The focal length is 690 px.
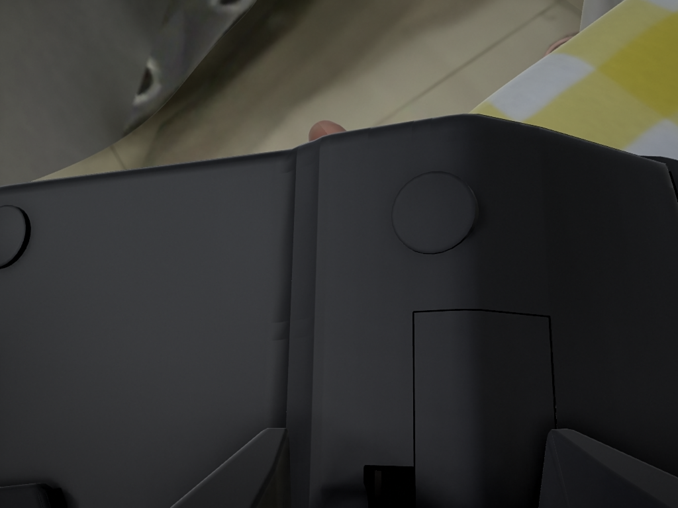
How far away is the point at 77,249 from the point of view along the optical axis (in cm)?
12.4

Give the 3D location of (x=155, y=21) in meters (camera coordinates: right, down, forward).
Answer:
(-0.235, -0.298, 0.889)

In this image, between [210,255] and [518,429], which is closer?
[518,429]

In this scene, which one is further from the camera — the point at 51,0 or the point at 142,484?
the point at 51,0

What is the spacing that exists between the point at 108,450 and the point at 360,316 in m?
0.048

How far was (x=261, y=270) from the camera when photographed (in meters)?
0.110

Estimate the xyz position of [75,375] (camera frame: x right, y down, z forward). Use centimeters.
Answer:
(-4.4, 2.0, 11.7)

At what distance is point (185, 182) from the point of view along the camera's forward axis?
0.119 meters

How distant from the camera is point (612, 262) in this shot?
4.11 inches

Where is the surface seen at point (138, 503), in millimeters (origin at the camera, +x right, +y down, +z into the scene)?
(-31, 39, 107)

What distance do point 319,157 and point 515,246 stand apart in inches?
1.29

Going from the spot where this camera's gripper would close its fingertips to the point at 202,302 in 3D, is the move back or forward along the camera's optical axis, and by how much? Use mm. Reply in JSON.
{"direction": "forward", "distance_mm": 26}

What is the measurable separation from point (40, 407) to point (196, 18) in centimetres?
86.7

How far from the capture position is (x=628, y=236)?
0.108 m

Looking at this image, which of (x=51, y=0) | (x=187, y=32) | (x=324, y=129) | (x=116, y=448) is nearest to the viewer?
(x=116, y=448)

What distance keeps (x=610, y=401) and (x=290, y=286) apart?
49 millimetres

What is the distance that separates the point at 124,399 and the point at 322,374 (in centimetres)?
3.6

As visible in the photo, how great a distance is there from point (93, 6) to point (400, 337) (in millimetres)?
880

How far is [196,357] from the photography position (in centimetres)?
11.0

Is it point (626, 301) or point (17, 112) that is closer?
point (626, 301)

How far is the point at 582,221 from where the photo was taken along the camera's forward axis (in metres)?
0.104

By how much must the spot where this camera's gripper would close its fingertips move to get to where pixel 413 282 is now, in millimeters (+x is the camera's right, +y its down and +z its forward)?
(1, -23, 11)

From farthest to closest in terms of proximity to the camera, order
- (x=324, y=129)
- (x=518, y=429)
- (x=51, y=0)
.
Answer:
(x=51, y=0)
(x=324, y=129)
(x=518, y=429)

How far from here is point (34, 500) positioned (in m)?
0.107

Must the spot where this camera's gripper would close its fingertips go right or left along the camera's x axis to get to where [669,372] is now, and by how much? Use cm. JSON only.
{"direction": "right", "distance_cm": 4.0}

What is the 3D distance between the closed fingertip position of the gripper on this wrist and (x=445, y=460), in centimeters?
0.5

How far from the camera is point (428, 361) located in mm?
93
